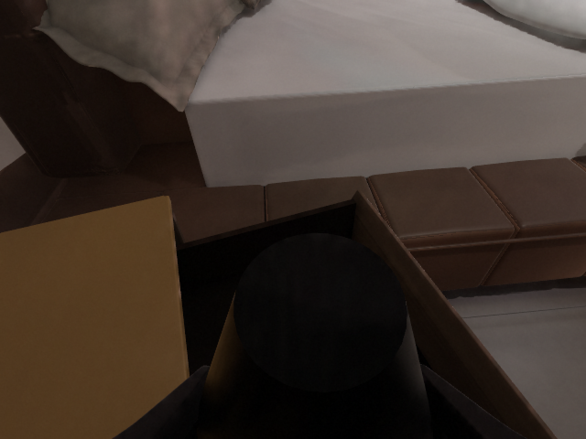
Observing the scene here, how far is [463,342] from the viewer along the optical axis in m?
0.329

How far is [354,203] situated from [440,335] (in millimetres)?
208

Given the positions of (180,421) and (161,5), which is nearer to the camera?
(180,421)

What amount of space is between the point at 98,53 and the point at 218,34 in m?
0.311

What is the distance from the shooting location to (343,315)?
4.3cm

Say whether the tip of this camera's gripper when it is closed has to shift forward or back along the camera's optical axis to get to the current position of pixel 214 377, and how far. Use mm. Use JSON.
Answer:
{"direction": "back", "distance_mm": 45}

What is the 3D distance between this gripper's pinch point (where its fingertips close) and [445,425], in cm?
4.0

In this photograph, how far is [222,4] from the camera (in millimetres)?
829

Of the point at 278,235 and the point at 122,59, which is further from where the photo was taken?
the point at 122,59

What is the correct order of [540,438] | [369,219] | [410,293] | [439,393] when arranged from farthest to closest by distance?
[369,219] → [410,293] → [540,438] → [439,393]

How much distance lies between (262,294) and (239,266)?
1.479 ft

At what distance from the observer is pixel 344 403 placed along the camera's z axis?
0.038 m

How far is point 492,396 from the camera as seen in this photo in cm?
30.1

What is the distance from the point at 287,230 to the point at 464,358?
26.3cm

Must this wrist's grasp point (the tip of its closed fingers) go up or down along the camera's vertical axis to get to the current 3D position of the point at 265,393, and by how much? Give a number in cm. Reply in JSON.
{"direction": "up", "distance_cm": 3.0}

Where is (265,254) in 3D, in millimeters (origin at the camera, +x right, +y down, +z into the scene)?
(-4, 6, 50)

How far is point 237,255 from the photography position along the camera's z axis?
46.8cm

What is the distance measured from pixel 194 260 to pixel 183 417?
38.2 centimetres

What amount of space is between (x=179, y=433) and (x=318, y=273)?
61 mm

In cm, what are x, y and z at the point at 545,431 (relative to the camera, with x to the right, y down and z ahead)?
(20.8, 17.5, 26.4)

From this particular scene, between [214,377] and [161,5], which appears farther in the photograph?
[161,5]

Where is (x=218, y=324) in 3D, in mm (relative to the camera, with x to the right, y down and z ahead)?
(-103, 145, 442)

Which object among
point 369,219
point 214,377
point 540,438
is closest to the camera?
point 214,377

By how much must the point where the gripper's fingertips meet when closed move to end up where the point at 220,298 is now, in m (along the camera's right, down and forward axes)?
(-0.113, 0.064, 0.367)

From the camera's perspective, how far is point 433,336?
0.367 meters

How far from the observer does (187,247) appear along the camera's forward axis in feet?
1.398

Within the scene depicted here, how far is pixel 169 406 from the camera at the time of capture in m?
0.077
